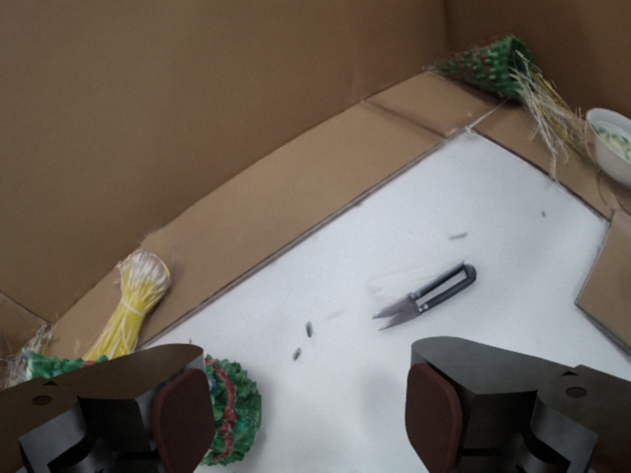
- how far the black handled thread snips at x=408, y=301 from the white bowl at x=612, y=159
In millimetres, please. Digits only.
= 286
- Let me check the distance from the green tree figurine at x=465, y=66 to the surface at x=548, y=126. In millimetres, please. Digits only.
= 160
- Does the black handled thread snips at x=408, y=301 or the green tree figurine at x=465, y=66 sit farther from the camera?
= green tree figurine
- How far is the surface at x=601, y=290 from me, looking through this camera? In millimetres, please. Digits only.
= 152
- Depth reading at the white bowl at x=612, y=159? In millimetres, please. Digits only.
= 172
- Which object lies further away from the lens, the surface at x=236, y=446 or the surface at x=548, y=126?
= surface at x=548, y=126
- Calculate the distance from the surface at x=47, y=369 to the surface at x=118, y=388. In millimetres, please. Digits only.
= 94
